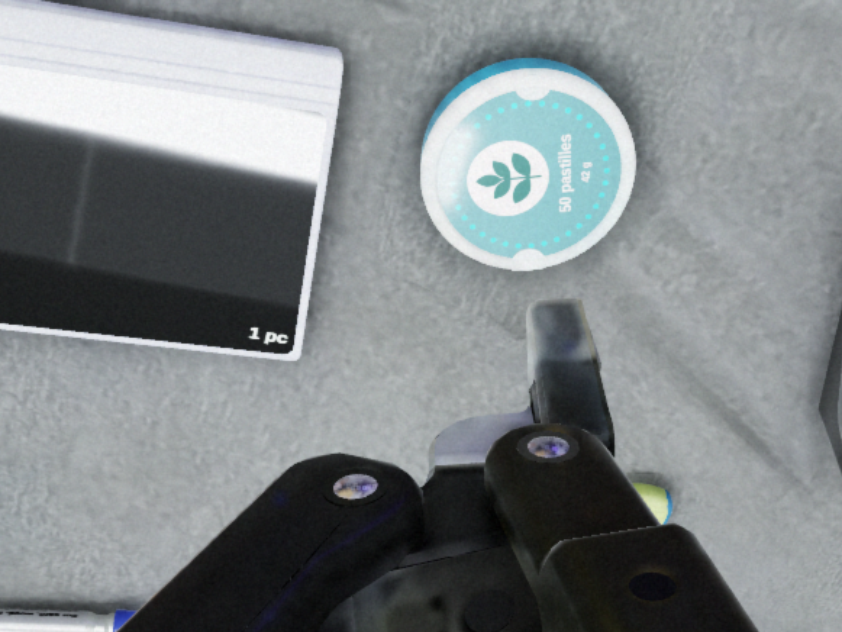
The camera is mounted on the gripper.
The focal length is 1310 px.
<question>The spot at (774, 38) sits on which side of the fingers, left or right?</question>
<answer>right</answer>
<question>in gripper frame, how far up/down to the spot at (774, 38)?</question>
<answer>down: 24 mm</answer>
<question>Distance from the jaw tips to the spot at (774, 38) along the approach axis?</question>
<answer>approx. 319 mm</answer>
